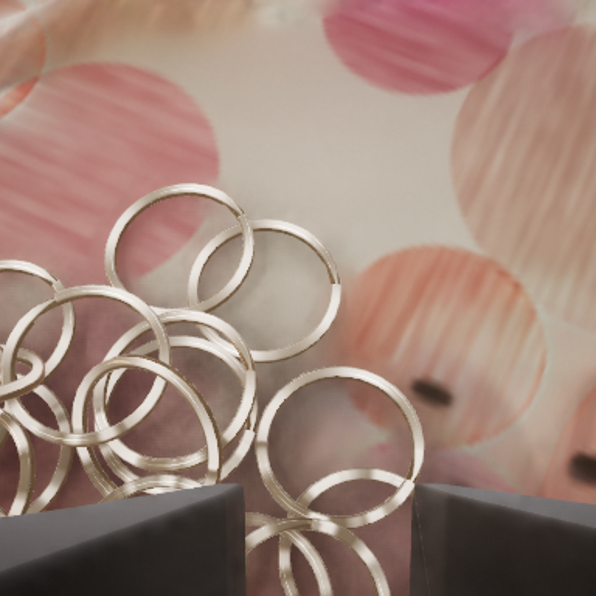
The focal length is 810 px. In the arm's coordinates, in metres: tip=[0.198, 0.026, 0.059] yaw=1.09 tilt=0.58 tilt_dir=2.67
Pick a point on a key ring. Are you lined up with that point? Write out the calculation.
Key ring: at (93, 292)
Spot straight below the gripper: (321, 581)
Gap right in the picture ≈ -0.034 m
Gap up in the picture ≈ 0.042 m
Picture right, in the arm's axes = (cos(yaw), sin(yaw)) = (cos(1.09), sin(1.09)) = (0.462, 0.887)
Picture up, in the arm's axes = (-sin(yaw), cos(yaw)) = (-0.887, 0.462)
Move = gap right * picture right + gap up * picture up = -0.034 * (0.462, 0.887) + 0.042 * (-0.887, 0.462) = (-0.053, -0.011) m
Goal = tip + move = (0.198, 0.026) + (-0.053, -0.011) = (0.145, 0.015) m
Length of the move = sqrt((-0.053)^2 + (-0.011)^2) = 0.054 m
Lined up (within 0.02 m)? 0.054 >= 0.02, so no
